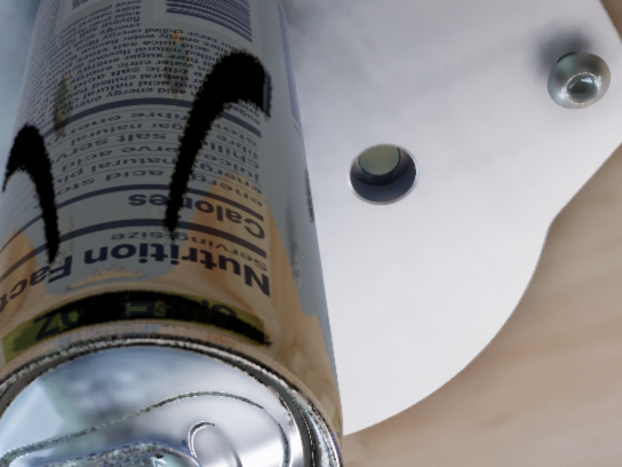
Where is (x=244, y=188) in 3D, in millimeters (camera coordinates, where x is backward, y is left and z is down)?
(-201, 10, -6)

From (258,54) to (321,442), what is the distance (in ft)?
0.281

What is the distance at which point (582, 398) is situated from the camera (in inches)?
15.00

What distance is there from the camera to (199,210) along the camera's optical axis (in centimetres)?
19.0

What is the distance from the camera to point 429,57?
0.985 feet

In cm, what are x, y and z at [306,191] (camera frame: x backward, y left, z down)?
(-22.5, 0.1, -0.7)

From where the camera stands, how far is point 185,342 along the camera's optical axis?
0.167 meters

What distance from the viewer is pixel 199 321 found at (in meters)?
0.172

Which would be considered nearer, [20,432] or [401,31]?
[20,432]

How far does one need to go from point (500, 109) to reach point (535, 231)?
0.034 meters

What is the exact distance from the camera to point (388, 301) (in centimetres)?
33.5

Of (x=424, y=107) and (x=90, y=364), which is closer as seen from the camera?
(x=90, y=364)

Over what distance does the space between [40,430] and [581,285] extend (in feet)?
0.698

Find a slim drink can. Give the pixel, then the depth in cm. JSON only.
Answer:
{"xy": [166, 345], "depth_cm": 17.3}

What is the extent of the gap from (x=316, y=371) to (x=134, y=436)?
25mm

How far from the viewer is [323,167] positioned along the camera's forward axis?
1.028 ft

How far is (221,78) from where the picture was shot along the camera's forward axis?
226 mm
